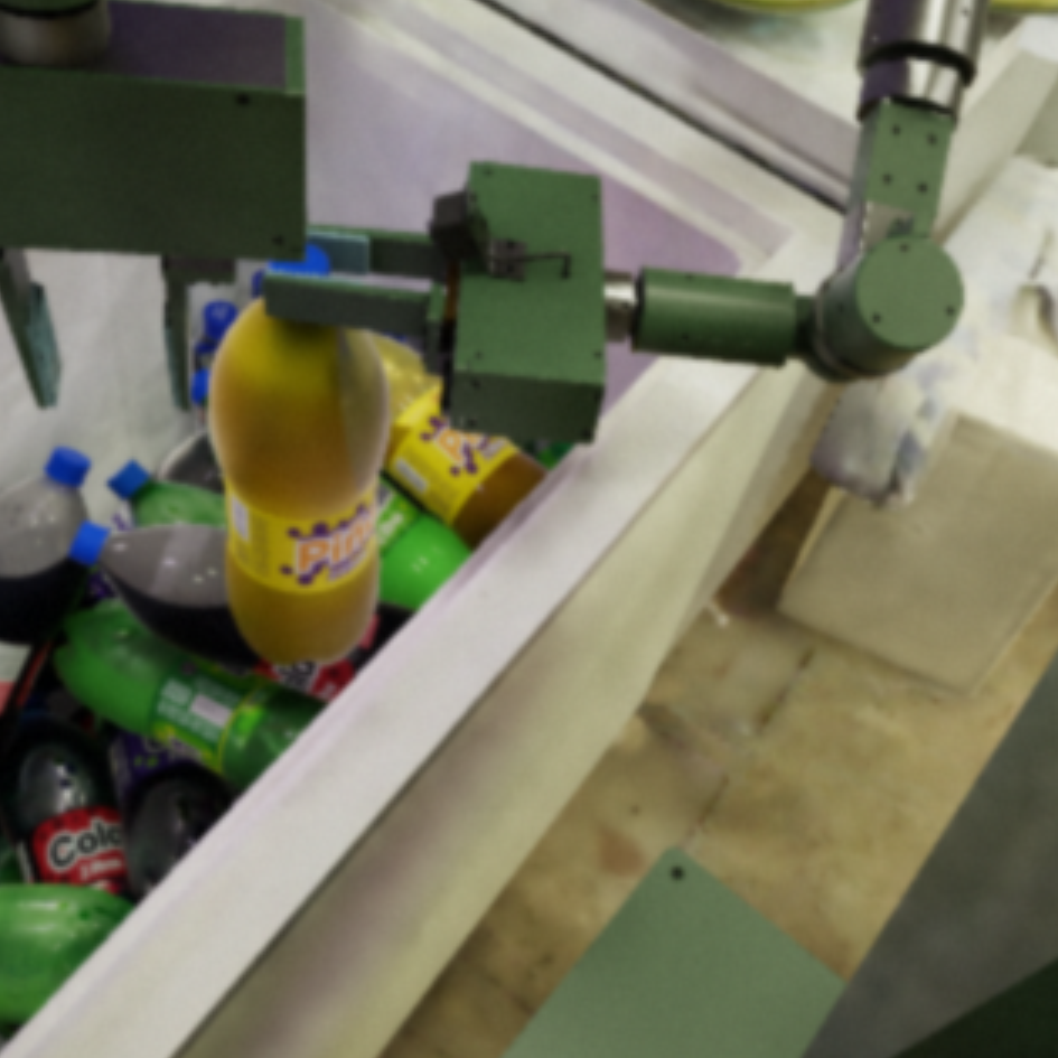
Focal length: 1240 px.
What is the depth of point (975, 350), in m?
1.279
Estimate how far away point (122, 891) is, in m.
0.992
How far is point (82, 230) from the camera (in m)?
0.422
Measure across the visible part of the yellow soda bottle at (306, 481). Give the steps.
Actual size ≈ 8.3 cm
Endpoints: (225, 481), (376, 481)
Size in the image = 376 - 225 = 151 px
